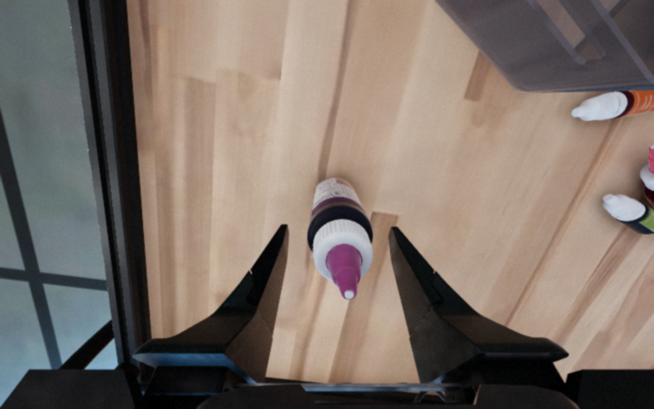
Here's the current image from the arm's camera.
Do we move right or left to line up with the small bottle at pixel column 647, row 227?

right

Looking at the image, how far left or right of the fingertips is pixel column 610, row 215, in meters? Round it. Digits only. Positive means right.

0.24

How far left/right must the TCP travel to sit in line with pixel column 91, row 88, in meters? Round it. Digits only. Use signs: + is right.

-0.16

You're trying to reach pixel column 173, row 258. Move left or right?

left

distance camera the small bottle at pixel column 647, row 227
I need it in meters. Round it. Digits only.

0.19

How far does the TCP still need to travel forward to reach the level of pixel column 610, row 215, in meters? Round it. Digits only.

0.05

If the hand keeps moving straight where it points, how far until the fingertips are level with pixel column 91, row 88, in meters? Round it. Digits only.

0.07

